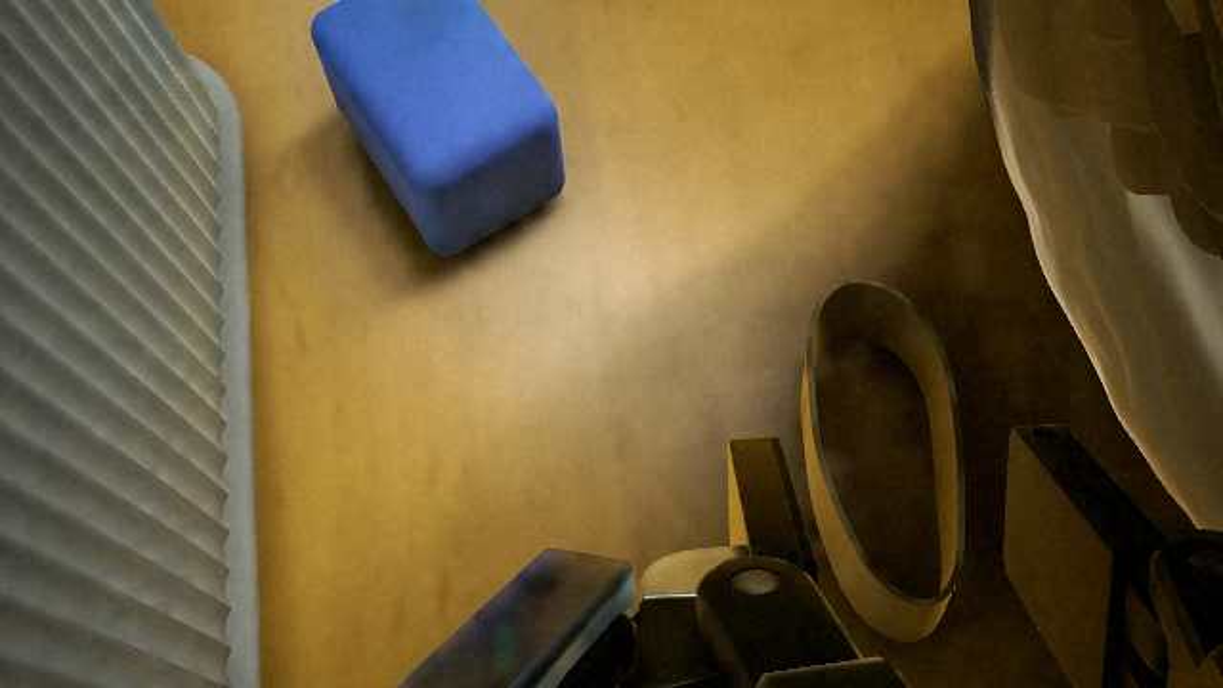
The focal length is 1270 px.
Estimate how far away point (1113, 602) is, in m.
0.135
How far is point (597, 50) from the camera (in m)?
0.248
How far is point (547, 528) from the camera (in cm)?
20.9
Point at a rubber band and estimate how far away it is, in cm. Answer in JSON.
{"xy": [876, 312], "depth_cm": 21.4}
